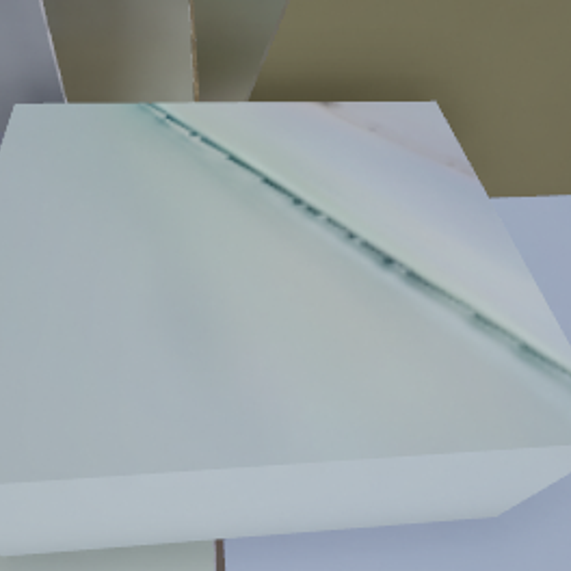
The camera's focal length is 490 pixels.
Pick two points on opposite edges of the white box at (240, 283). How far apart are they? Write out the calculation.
Actual size ~ 8.5 cm
Opposite edges: (226, 101), (260, 536)
Size in the image = sqrt((260 - 226)**2 + (536 - 101)**2) = 436 px
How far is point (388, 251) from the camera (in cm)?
8.2
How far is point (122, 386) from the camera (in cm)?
6.5
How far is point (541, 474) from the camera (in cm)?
7.3
